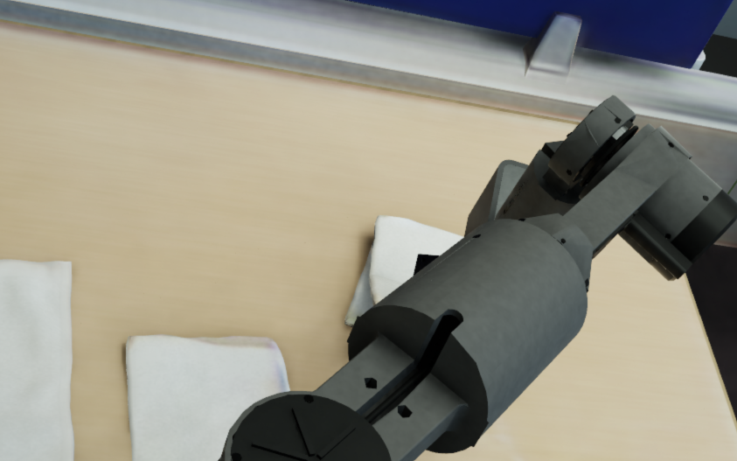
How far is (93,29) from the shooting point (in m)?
1.089

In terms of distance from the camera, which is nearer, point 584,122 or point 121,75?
point 584,122

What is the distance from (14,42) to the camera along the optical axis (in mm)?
1051

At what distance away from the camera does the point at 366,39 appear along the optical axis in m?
1.121

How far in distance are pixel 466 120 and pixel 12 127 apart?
0.495 metres

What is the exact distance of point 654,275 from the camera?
1.045 m

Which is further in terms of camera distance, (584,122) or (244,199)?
(244,199)

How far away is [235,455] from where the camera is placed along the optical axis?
0.354 m

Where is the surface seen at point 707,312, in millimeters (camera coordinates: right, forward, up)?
(724, 2090, -175)

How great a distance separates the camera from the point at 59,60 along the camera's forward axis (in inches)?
41.30

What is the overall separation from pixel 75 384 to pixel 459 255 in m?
0.455

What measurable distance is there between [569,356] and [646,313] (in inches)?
4.69

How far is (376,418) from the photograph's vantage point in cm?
39.8

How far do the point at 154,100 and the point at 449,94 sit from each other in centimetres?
34.6

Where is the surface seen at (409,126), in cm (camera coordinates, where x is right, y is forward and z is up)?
(4.7, 111.8, 11.8)

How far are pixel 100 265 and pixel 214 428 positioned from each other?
19.1 centimetres

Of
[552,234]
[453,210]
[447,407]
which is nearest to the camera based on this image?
[447,407]

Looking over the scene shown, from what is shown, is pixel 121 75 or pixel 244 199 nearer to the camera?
pixel 244 199

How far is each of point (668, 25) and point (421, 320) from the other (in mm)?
853

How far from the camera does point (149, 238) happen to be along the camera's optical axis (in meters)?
0.910

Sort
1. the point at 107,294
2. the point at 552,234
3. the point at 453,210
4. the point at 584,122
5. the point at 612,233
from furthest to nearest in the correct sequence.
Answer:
the point at 453,210 > the point at 107,294 > the point at 584,122 > the point at 612,233 > the point at 552,234

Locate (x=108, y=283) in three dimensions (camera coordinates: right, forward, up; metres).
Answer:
(-0.224, 0.864, -0.046)

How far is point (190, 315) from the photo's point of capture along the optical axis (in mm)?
862
